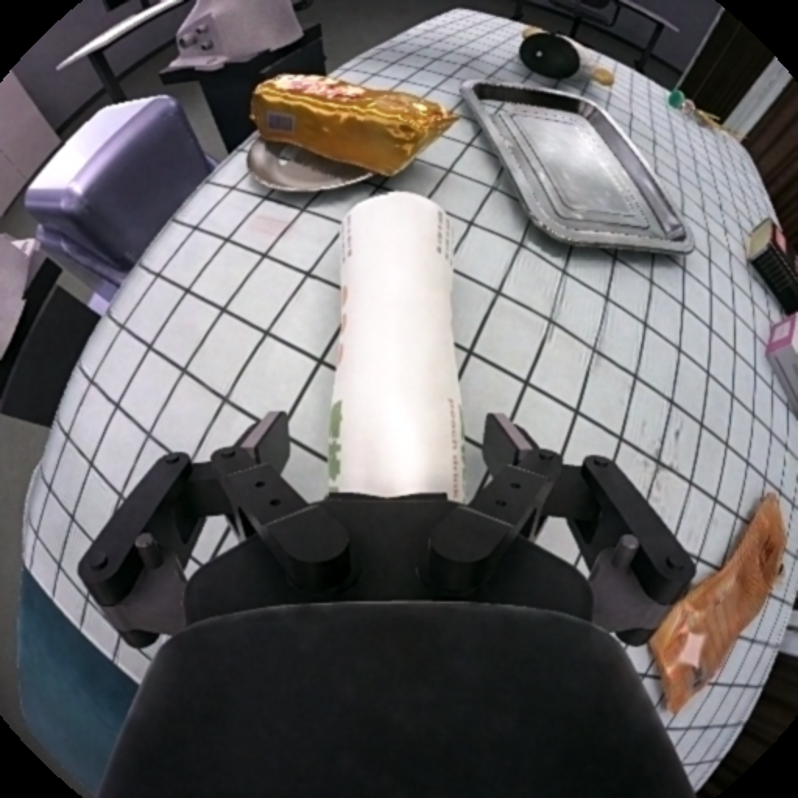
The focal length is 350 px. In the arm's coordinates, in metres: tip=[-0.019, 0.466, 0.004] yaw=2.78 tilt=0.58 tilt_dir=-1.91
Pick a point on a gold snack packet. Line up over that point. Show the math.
Gold snack packet: at (315, 103)
Spot straight below the gripper: (387, 437)
Error right in the picture ≈ -0.053 m
Error up in the picture ≈ 0.219 m
Picture right, in the arm's axes = (cos(yaw), sin(yaw)) = (cos(2.78), sin(2.78)) = (-0.935, 0.354)
Picture up, in the arm's axes = (-sin(yaw), cos(yaw)) = (-0.354, -0.935)
Move = error right × picture right + error up × picture up = -0.053 × (-0.935, 0.354) + 0.219 × (-0.354, -0.935) = (-0.028, -0.224) m
Target = tip + move = (-0.019, 0.466) + (-0.028, -0.224) = (-0.047, 0.242) m
Distance to move = √((-0.028)² + (-0.224)²) = 0.226 m
Lined up to begin with (within 0.02 m)? 0.226 ≥ 0.02, so no
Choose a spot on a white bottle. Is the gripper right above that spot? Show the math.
White bottle: at (398, 237)
Spot straight below the gripper: (387, 437)
Error right in the picture ≈ 0.004 m
Error up in the picture ≈ 0.082 m
Picture right, in the arm's axes = (cos(yaw), sin(yaw)) = (cos(2.78), sin(2.78)) = (-0.935, 0.354)
Picture up, in the arm's axes = (-sin(yaw), cos(yaw)) = (-0.354, -0.935)
Move = error right × picture right + error up × picture up = 0.004 × (-0.935, 0.354) + 0.082 × (-0.354, -0.935) = (-0.033, -0.075) m
Target = tip + move = (-0.019, 0.466) + (-0.033, -0.075) = (-0.052, 0.391) m
Distance to move = √((-0.033)² + (-0.075)²) = 0.082 m
Lined up (within 0.02 m)? 0.082 ≥ 0.02, so no
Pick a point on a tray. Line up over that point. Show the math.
Tray: at (574, 147)
Spot straight below the gripper: (387, 437)
Error right in the picture ≈ 0.179 m
Error up in the picture ≈ 0.277 m
Picture right, in the arm's axes = (cos(yaw), sin(yaw)) = (cos(2.78), sin(2.78)) = (-0.935, 0.354)
Picture up, in the arm's axes = (-sin(yaw), cos(yaw)) = (-0.354, -0.935)
Move = error right × picture right + error up × picture up = 0.179 × (-0.935, 0.354) + 0.277 × (-0.354, -0.935) = (-0.265, -0.196) m
Target = tip + move = (-0.019, 0.466) + (-0.265, -0.196) = (-0.284, 0.270) m
Distance to move = √((-0.265)² + (-0.196)²) = 0.330 m
Lined up to begin with (within 0.02 m)? 0.330 ≥ 0.02, so no
